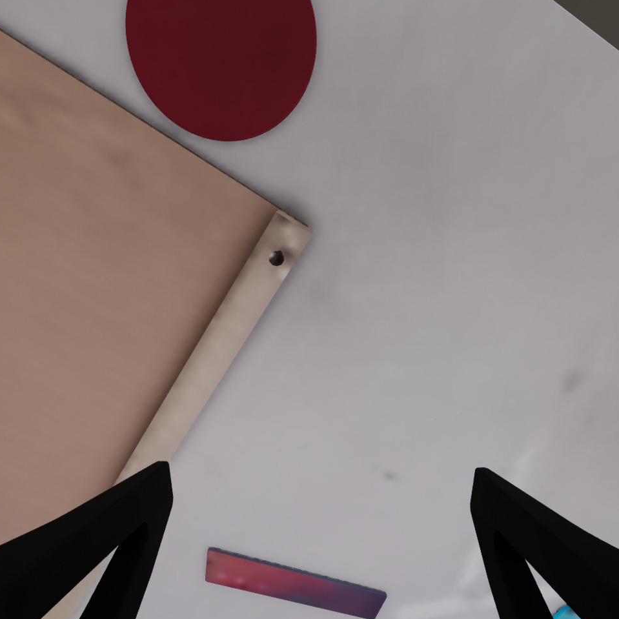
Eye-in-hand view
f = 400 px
For alignment with the red round coaster at (220, 56), would you move the gripper left or right? -> Left.
Lateral shift needed to align the end effector with the flat rectangular strip at (259, 578) in cm? -> 4.8 cm left.
Point (24, 302) right of the gripper? -> No.
Give the along-axis distance from the fingertip plane to the red round coaster at (220, 56). Give it in cm. -> 12.4 cm.
Distance and direction, both horizontal and vertical, from the gripper's aim to point (374, 605) in cm? -> 3.6 cm right, 22.3 cm down.
